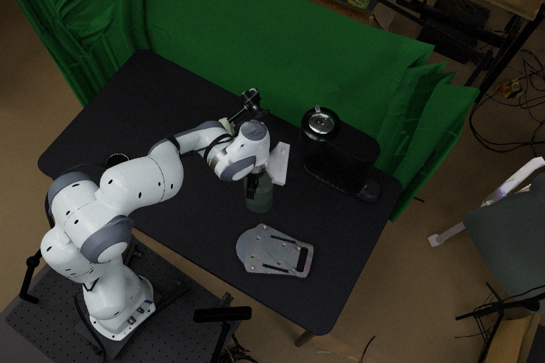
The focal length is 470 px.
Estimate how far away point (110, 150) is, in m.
1.868
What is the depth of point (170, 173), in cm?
105.6
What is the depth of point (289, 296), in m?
1.671
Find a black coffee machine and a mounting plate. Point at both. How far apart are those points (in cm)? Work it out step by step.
Black coffee machine: pixel (348, 150), depth ~ 158.9 cm
Mounting plate: pixel (254, 253), depth ~ 170.6 cm
Gap in the image plane ~ 48.8 cm
Depth gap = 170.6 - 158.9 = 11.7 cm
Total distance = sqrt(gap in the image plane**2 + depth gap**2) = sqrt(48.8**2 + 11.7**2) = 50.2 cm
